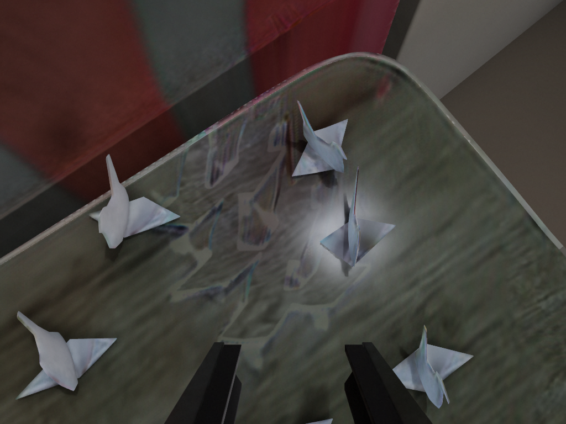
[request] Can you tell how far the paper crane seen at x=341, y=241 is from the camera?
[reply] 27.9 cm
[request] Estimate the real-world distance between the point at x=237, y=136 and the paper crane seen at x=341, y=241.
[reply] 10.3 cm
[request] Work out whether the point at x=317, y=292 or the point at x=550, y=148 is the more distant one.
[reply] the point at x=550, y=148
